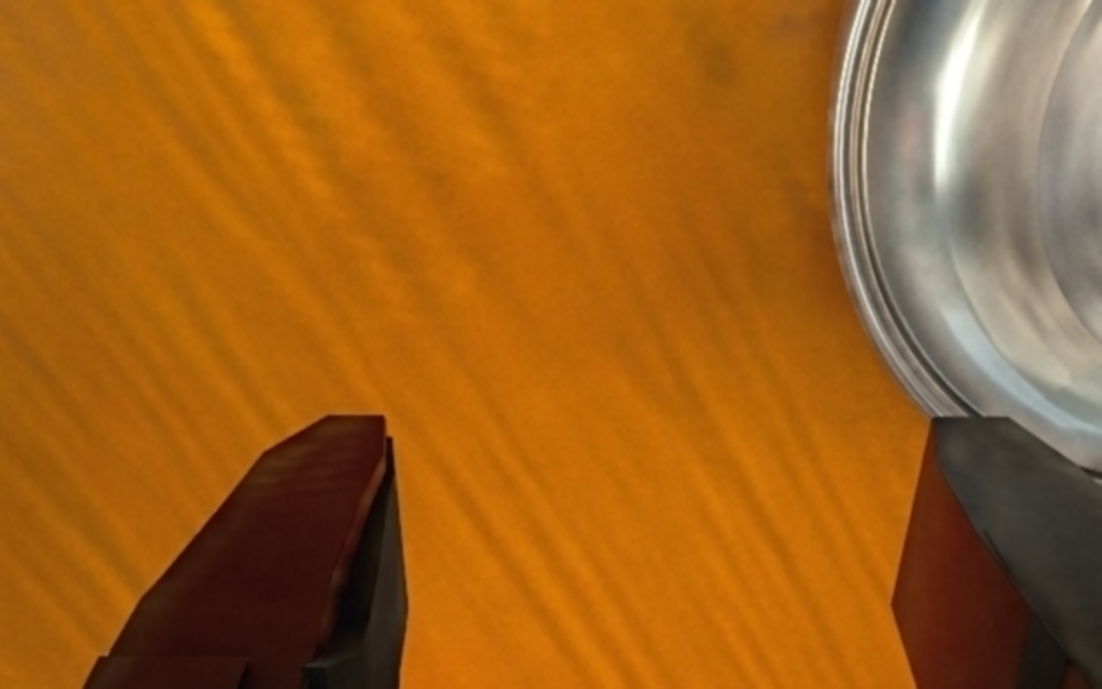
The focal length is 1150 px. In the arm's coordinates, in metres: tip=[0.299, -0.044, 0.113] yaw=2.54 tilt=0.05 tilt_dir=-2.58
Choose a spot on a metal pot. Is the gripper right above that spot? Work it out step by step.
Metal pot: pixel (839, 74)
Going straight down, the gripper lands at: (620, 327)
Offset right in the image ~ 0.020 m
Offset up in the image ~ 0.042 m
Image right, in the arm's axes = (cos(yaw), sin(yaw)) = (cos(2.54), sin(2.54)) = (-0.824, 0.566)
Image up, in the arm's axes = (-sin(yaw), cos(yaw)) = (-0.566, -0.824)
Move = offset right * image right + offset up * image up = 0.020 * (-0.824, 0.566) + 0.042 * (-0.566, -0.824) = (-0.040, -0.023) m
New position = tip + move = (0.299, -0.044) + (-0.040, -0.023) = (0.259, -0.067) m
Distance to move = sqrt((-0.040)**2 + (-0.023)**2) = 0.046 m
Lined up (within 0.02 m)? 0.046 >= 0.02, so no
